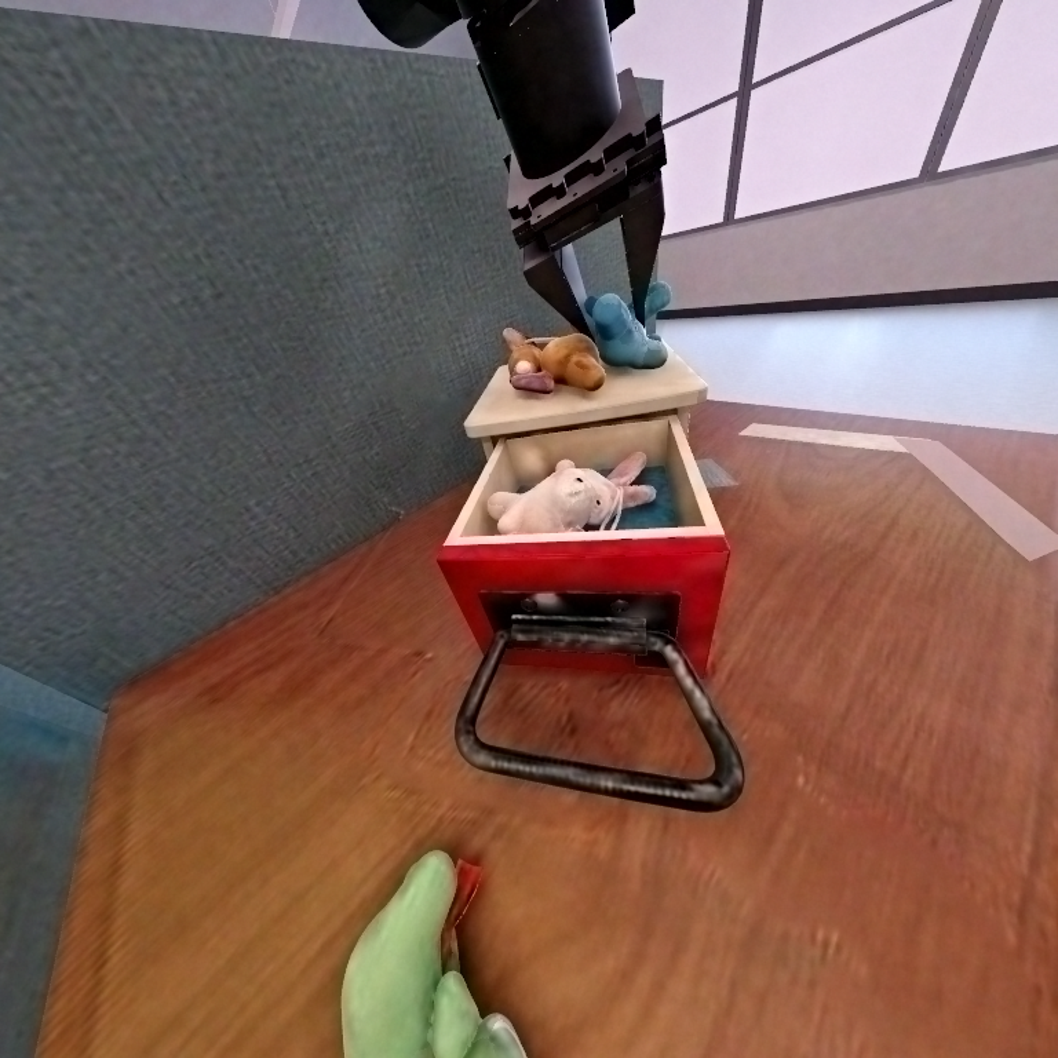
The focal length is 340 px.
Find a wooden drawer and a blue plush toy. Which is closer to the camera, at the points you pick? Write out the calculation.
Wooden drawer: pixel (649, 628), depth ≈ 14.7 cm
Blue plush toy: pixel (612, 340), depth ≈ 22.4 cm
Comparison: 14.7 < 22.4
Answer: wooden drawer
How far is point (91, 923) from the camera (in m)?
0.141
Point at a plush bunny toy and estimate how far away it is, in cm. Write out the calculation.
Position in the image: (582, 506)
Edges: (487, 506), (654, 487)
Size in the image = sqrt((654 - 487)^2 + (506 - 487)^2) = 168 px
Real size ≈ 9.1 cm
Depth = focal length * real size / size in the image = 340 * 9.1 / 168 = 18.4 cm
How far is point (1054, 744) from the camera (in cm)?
12.7
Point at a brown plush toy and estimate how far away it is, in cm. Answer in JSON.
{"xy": [572, 364], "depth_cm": 21.8}
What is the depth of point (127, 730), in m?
0.211
